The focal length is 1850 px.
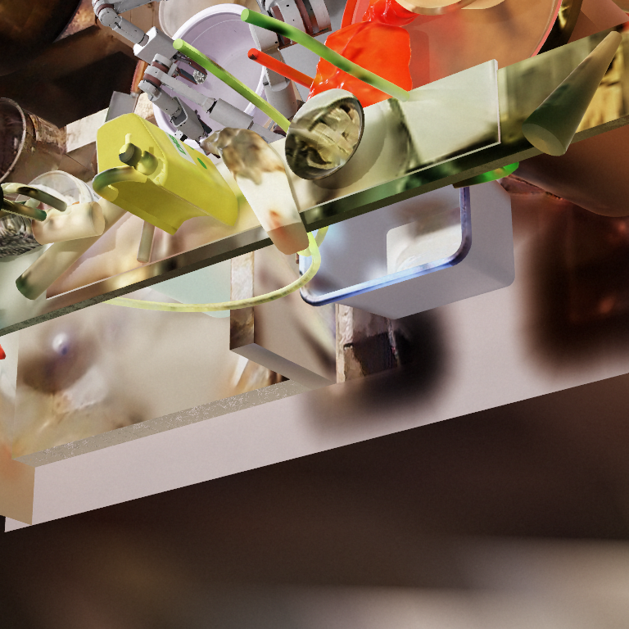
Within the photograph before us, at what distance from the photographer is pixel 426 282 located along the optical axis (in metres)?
4.466

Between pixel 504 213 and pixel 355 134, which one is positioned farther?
pixel 504 213

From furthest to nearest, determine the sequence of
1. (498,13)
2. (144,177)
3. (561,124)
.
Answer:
(498,13) → (144,177) → (561,124)

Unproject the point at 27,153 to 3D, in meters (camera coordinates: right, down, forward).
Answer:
(-0.818, -0.458, 5.258)

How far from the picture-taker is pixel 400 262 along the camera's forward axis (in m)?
4.767

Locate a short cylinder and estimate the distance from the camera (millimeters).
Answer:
[328,126], 3616 millimeters

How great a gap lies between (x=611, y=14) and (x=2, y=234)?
4.553 feet

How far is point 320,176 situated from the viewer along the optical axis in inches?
138.72

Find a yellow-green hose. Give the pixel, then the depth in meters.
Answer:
[257,300], 4.396 meters

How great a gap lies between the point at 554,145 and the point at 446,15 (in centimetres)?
88.2

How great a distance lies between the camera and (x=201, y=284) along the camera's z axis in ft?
15.716

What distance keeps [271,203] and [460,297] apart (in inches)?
42.94

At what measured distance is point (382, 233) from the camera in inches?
189.92

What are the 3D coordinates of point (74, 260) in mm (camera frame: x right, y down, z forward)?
(-510, -114, 3928)

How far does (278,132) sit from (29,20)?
1.011m

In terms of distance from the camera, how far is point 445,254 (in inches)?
184.41

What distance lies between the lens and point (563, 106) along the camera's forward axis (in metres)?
3.170

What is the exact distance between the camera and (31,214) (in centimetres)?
378.9
